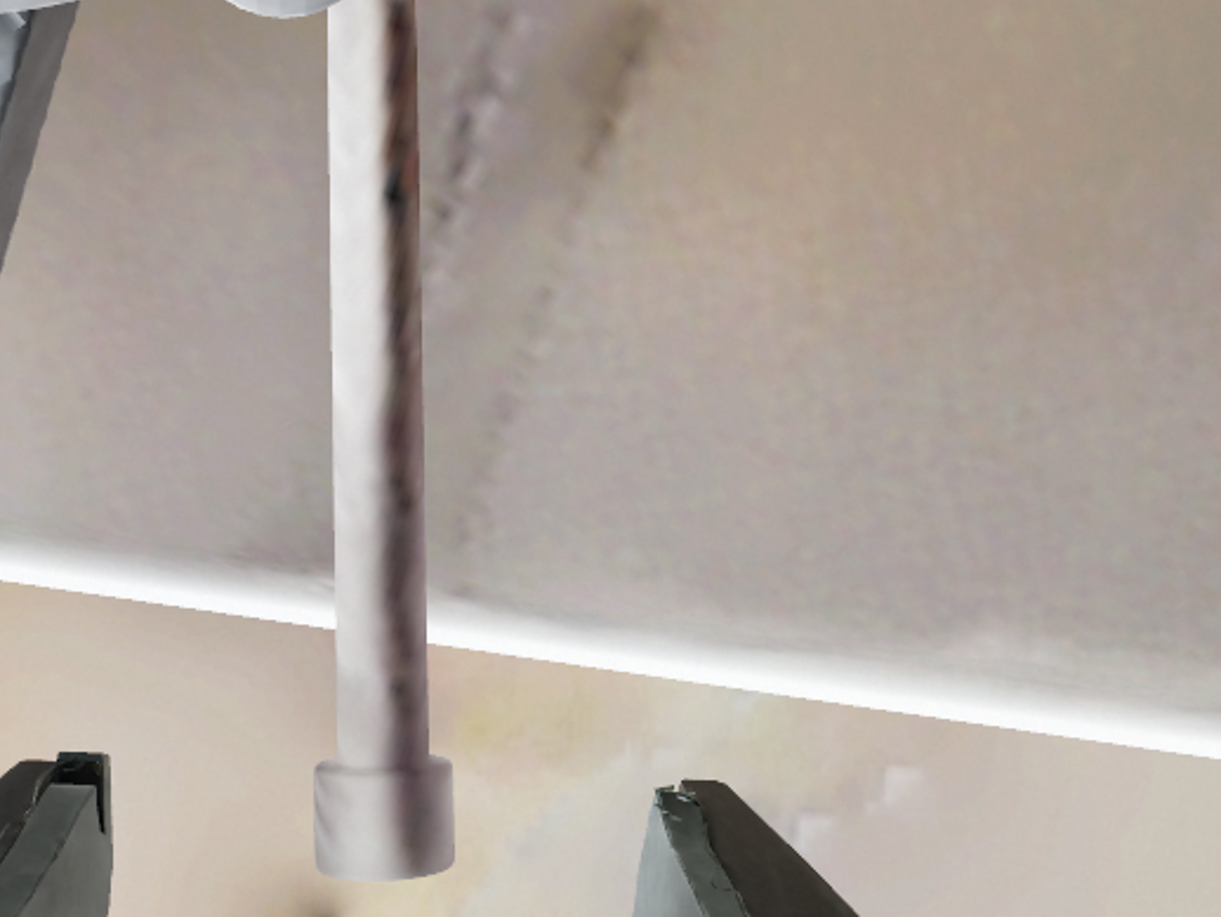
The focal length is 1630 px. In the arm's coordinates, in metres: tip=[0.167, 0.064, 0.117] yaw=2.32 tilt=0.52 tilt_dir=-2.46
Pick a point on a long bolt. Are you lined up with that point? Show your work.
Long bolt: at (375, 790)
Going straight down, the gripper lands at: (355, 664)
Gap right in the picture ~ 0.003 m
Gap up in the picture ~ -0.012 m
Picture right, in the arm's axes = (cos(yaw), sin(yaw)) = (cos(2.32), sin(2.32)) = (-0.681, 0.732)
Picture up, in the arm's axes = (-sin(yaw), cos(yaw)) = (-0.732, -0.681)
Move = gap right * picture right + gap up * picture up = 0.003 * (-0.681, 0.732) + (-0.012) * (-0.732, -0.681) = (0.007, 0.010) m
Target = tip + move = (0.167, 0.064) + (0.007, 0.010) = (0.174, 0.074) m
Length of the move = sqrt(0.007**2 + 0.010**2) = 0.012 m
Lined up (within 0.02 m)? 0.012 < 0.02, so yes
